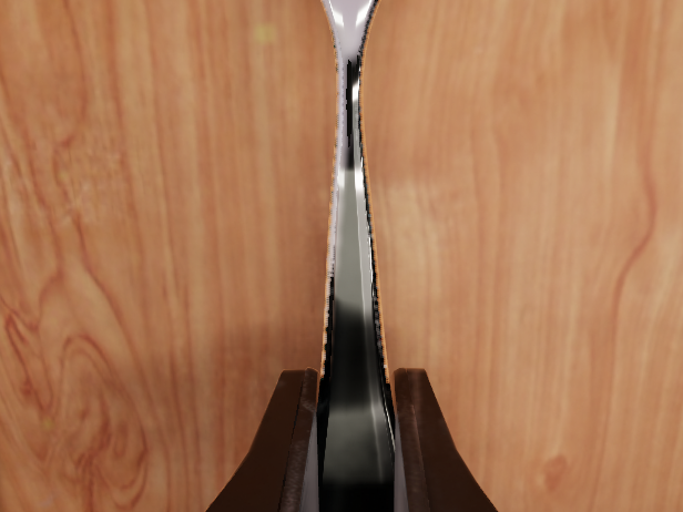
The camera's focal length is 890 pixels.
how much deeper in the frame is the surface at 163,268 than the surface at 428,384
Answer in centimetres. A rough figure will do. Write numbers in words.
Three centimetres.

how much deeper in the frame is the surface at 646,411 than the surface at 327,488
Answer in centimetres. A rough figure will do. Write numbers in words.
Three centimetres.

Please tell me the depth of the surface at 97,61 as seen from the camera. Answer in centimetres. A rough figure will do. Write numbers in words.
Sixteen centimetres.

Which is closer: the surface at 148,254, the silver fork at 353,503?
The silver fork at 353,503.

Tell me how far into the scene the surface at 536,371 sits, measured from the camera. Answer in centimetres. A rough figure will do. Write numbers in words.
Eighteen centimetres.

